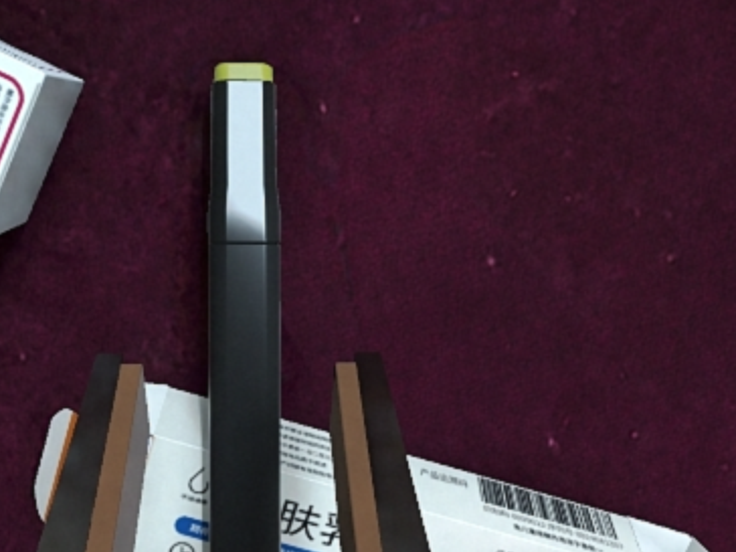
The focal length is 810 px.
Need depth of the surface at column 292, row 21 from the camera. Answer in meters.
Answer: Looks like 0.177 meters.
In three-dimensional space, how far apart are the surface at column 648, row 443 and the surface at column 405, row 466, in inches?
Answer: 4.8 inches or so.
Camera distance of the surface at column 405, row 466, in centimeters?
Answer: Maybe 10.4 centimeters.
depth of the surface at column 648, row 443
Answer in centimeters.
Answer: Close to 20.7 centimeters.
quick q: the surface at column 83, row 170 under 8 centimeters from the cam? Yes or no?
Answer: no
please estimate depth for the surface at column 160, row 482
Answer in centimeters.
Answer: It's 17.5 centimeters away.
